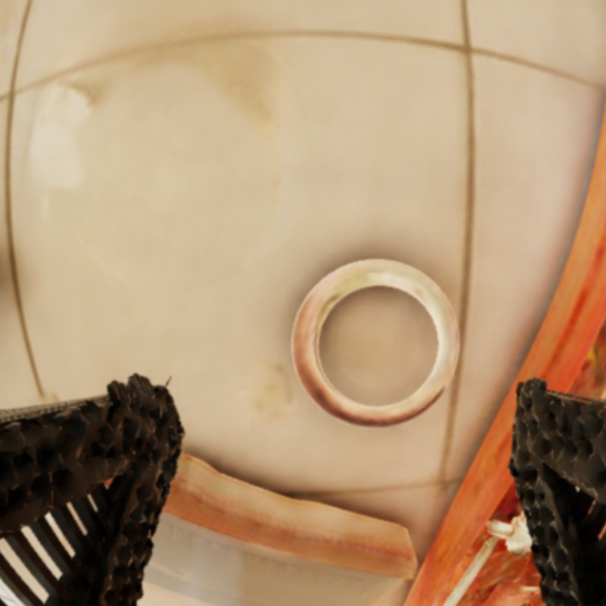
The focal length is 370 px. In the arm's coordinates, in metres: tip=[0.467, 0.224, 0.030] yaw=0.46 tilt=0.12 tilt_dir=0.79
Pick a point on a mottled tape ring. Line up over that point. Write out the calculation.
Mottled tape ring: at (322, 393)
Spot straight below the gripper: (324, 317)
Error right in the picture: about -0.002 m
Error up in the picture: about -0.018 m
Picture right, in the arm's axes = (cos(yaw), sin(yaw)) = (cos(0.46), sin(0.46)) = (0.896, 0.444)
Picture up, in the arm's axes = (-sin(yaw), cos(yaw)) = (-0.444, 0.896)
Move = error right * picture right + error up * picture up = -0.002 * (0.896, 0.444) + (-0.018) * (-0.444, 0.896) = (0.006, -0.017) m
Target = tip + move = (0.467, 0.224) + (0.006, -0.017) = (0.473, 0.207) m
Length of the move = sqrt(0.006^2 + (-0.017)^2) = 0.018 m
Already lined up (within 0.02 m)? 0.018 < 0.02, so yes
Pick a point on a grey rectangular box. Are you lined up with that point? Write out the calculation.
Grey rectangular box: at (222, 555)
Spot straight below the gripper: (324, 317)
Error right in the picture: about -0.052 m
Error up in the picture: about -0.103 m
Picture right, in the arm's axes = (cos(yaw), sin(yaw)) = (cos(0.46), sin(0.46)) = (0.896, 0.444)
Picture up, in the arm's axes = (-sin(yaw), cos(yaw)) = (-0.444, 0.896)
Move = error right * picture right + error up * picture up = -0.052 * (0.896, 0.444) + (-0.103) * (-0.444, 0.896) = (-0.001, -0.115) m
Target = tip + move = (0.467, 0.224) + (-0.001, -0.115) = (0.466, 0.109) m
Length of the move = sqrt((-0.001)^2 + (-0.115)^2) = 0.115 m
Lined up (within 0.02 m)? 0.115 >= 0.02, so no
